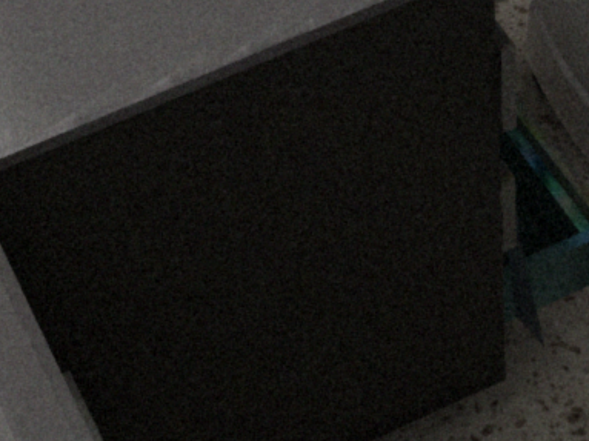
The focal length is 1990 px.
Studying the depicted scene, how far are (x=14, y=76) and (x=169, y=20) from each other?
16.7 cm

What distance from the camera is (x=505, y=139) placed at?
107.50 inches

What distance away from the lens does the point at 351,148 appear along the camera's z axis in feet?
7.064

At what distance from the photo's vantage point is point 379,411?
2.555 metres

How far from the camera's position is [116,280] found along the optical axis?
2137mm

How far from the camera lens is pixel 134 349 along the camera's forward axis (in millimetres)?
2237

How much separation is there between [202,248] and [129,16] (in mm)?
283

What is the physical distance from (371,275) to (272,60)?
0.420 metres

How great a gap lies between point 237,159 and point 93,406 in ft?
1.244

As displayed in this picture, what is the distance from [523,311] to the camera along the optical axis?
8.357ft

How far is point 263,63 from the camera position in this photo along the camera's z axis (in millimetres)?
1997

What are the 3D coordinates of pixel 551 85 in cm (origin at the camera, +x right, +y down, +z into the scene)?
(37.8, -19.9, 293.6)

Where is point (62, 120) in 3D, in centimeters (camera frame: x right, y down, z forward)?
(-22.7, -9.8, 194.6)

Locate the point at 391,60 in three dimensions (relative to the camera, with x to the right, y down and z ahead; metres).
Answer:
(0.101, -0.167, 2.080)

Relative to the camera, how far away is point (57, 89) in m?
1.972

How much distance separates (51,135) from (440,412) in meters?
0.933

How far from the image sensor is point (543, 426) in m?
2.659

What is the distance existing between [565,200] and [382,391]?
362 millimetres
